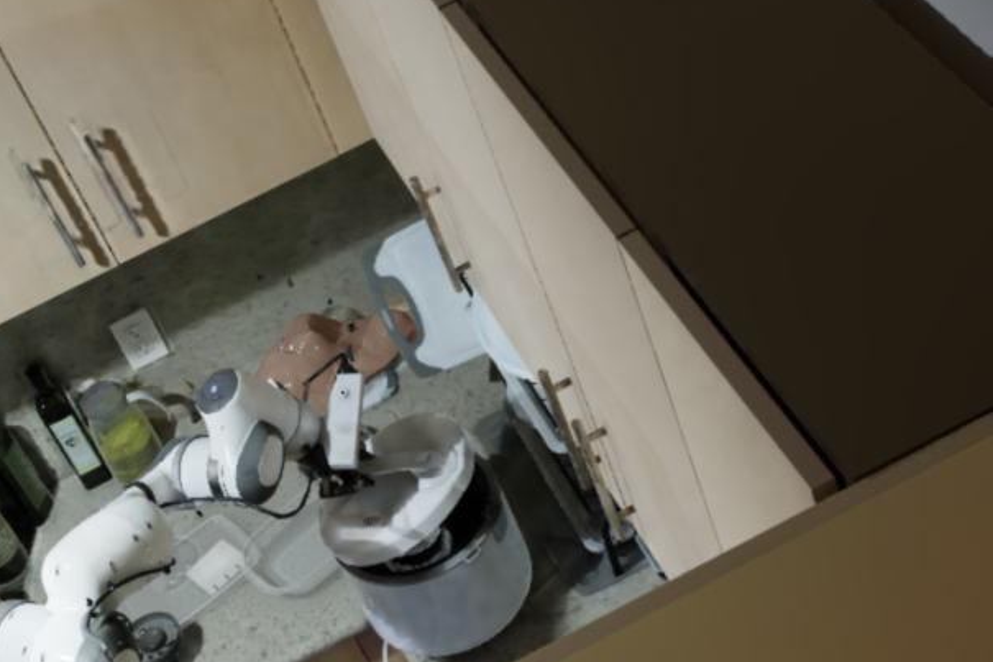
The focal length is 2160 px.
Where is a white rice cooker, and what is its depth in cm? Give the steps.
Position in the image: (409, 511)
Opposite edges: (369, 438), (486, 640)
Size in the image = √((486 - 369)² + (640 - 438)²) = 233 px
Physical size ≈ 34.2 cm
Depth = focal length · physical size / size in the image = 2160 · 34.2 / 233 = 317.0 cm
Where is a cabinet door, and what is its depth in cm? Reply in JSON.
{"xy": [575, 235], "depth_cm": 189.0}
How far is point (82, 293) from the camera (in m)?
3.551
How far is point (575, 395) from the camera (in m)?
2.428
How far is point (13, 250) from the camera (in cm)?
309.7
